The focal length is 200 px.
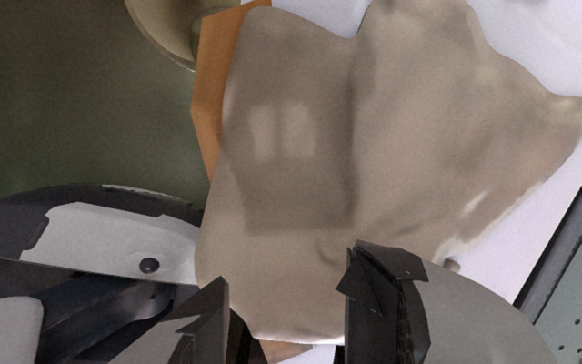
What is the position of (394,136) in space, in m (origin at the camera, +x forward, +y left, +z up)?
(0.130, -0.066, 0.029)

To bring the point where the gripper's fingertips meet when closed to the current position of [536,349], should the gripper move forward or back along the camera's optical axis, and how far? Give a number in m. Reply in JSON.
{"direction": "back", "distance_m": 0.047}

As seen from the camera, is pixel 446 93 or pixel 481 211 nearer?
pixel 446 93

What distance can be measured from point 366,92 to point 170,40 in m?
0.75

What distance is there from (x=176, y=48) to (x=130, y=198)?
498 millimetres

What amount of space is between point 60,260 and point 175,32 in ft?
2.42

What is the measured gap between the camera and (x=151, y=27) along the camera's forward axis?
0.52 m

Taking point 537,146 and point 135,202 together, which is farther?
point 135,202

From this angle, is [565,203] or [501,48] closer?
[501,48]

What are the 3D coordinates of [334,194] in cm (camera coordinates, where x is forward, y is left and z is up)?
(13.5, -2.9, -0.8)

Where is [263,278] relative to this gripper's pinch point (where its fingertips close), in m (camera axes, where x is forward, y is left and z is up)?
(0.066, 0.016, -0.022)

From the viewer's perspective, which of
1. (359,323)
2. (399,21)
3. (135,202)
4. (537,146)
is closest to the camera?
(359,323)

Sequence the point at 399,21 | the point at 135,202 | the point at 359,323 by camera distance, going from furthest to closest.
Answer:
the point at 135,202
the point at 399,21
the point at 359,323

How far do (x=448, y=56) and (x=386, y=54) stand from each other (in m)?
0.04

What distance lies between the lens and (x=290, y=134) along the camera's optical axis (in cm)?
12.5

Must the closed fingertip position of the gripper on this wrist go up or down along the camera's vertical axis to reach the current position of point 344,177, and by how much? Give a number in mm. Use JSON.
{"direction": "up", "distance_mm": 49}

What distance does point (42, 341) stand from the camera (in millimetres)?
476

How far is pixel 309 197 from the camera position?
5.29 inches

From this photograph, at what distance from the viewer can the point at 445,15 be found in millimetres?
119

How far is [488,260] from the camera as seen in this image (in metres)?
0.17

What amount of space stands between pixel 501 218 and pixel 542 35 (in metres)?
0.13

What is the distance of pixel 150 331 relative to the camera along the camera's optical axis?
0.05 meters

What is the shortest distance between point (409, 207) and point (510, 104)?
3.74 inches

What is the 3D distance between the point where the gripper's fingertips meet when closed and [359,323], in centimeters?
3.5

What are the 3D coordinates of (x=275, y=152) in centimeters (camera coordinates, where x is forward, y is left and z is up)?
(12.6, 0.9, 1.8)

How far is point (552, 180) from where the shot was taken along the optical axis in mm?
157

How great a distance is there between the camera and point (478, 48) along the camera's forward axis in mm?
125
